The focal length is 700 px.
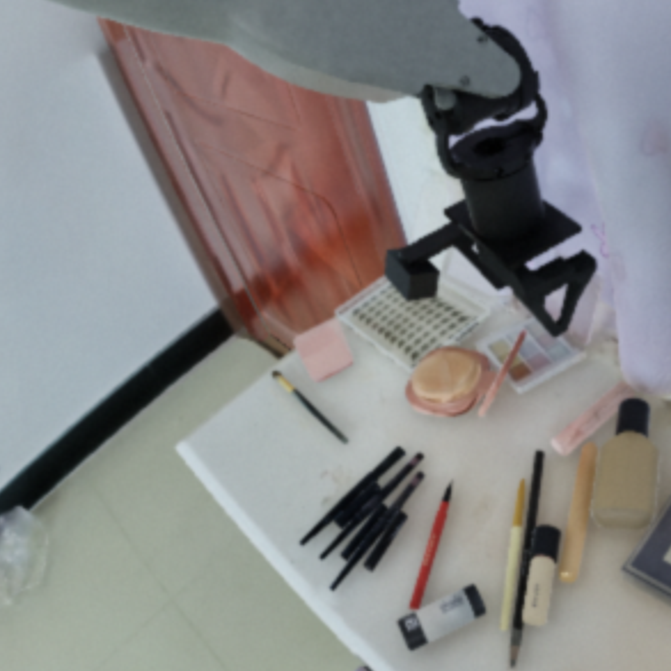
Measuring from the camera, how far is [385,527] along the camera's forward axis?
53.7cm

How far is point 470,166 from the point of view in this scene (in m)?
0.473

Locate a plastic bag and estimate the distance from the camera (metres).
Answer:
(5, 553), 1.578 metres

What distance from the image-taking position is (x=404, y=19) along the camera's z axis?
0.389 meters

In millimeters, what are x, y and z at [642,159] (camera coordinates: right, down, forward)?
(187, -113, 398)

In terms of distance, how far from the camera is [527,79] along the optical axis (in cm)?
42.7

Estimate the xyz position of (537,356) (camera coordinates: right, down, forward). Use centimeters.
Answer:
(17.9, 1.8, 60.4)

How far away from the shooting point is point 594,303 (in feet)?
1.890

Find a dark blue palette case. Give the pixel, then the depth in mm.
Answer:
(665, 553), 427 mm

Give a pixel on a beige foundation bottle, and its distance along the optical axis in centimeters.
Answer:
[624,498], 45.5 centimeters

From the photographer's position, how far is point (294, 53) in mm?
385

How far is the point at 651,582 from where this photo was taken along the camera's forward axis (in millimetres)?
416

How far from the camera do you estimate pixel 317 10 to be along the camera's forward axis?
1.243ft

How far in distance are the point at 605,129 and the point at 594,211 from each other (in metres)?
0.150
